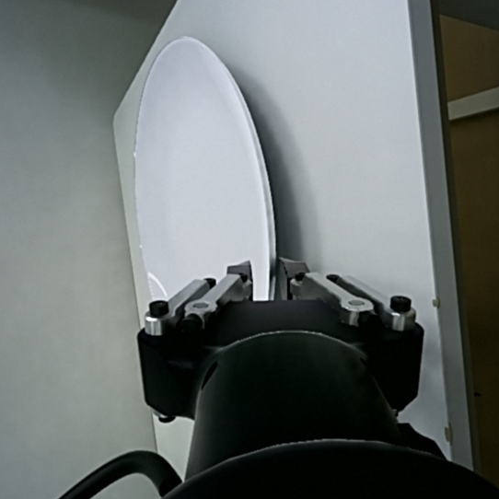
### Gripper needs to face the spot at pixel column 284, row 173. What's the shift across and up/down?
right by 1.4 cm / up by 5.6 cm

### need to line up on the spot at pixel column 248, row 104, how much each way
left by 0.9 cm / up by 10.2 cm

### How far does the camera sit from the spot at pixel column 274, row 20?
23.3 cm

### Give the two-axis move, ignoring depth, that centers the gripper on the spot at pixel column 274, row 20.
right by 0.7 cm / up by 14.8 cm

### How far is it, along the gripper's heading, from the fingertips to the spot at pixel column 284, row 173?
2.0 cm

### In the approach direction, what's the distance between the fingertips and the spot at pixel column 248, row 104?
6.1 cm

